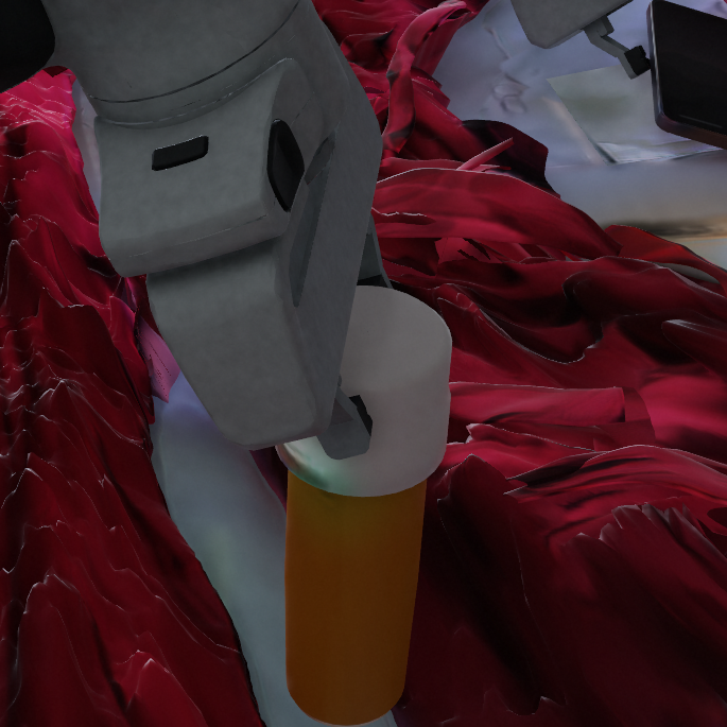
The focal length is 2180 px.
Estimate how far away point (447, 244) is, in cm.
119.1
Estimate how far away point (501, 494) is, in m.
1.032
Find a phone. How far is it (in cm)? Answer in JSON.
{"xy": [688, 51], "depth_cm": 148.5}
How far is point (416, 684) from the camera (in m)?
1.038
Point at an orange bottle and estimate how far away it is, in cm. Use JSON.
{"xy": [332, 633], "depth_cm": 93.2}
